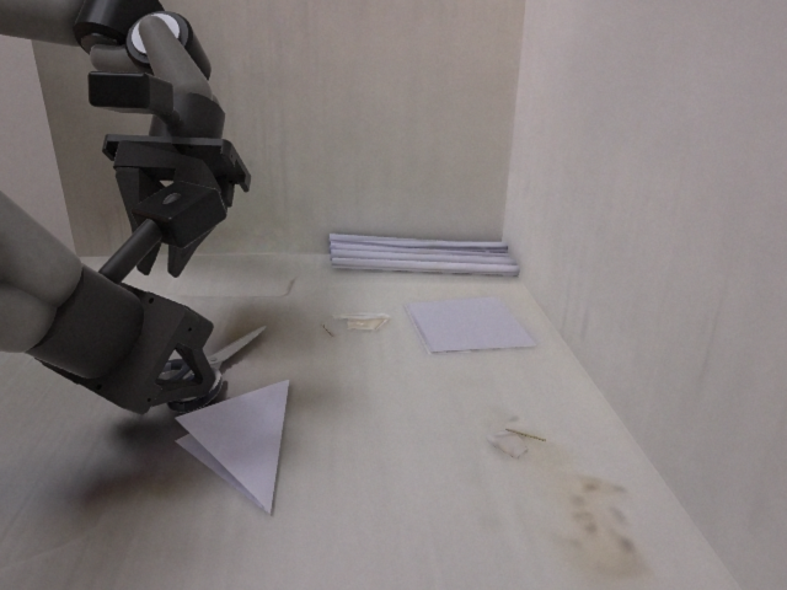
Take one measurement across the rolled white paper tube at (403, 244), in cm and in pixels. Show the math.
Real span ≈ 19.4 cm
Endpoints: (342, 243), (507, 247)
Apparent span = √((507 - 342)² + (247 - 243)²) = 165 px
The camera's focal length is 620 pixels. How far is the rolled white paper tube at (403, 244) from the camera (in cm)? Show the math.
Depth = focal length · real span / apparent span = 620 · 19.4 / 165 = 72.9 cm
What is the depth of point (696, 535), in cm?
35.1
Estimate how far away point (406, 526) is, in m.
0.352
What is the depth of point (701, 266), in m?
0.346
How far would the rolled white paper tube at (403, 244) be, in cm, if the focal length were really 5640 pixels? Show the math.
Depth = focal length · real span / apparent span = 5640 · 19.4 / 165 = 663.1 cm
